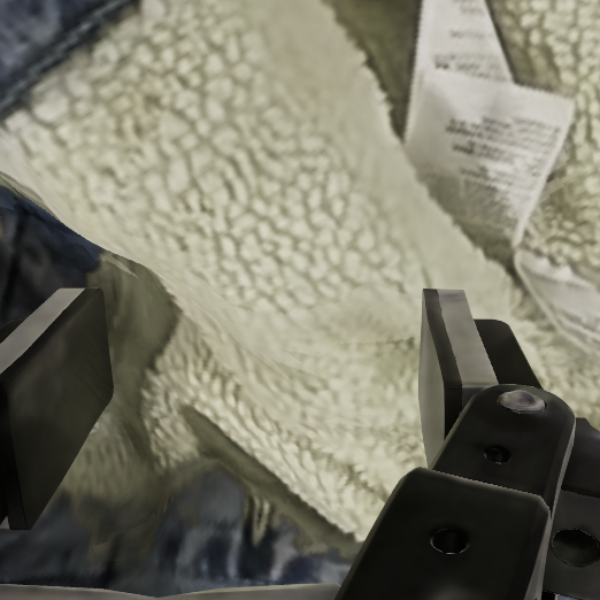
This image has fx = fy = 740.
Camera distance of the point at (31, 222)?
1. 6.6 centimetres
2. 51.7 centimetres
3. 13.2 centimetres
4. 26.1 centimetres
4.

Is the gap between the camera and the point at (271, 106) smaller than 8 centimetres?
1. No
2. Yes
1.

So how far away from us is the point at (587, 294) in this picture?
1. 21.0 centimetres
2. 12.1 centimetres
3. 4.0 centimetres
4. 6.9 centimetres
1.

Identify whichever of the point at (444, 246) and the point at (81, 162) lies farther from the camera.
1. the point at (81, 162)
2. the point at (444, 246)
2.

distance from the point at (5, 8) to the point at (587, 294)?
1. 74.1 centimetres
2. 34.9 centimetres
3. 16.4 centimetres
3.

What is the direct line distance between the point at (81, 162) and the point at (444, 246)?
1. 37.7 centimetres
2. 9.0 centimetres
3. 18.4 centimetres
2.

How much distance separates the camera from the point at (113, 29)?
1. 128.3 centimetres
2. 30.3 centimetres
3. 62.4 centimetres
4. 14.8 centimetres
4.

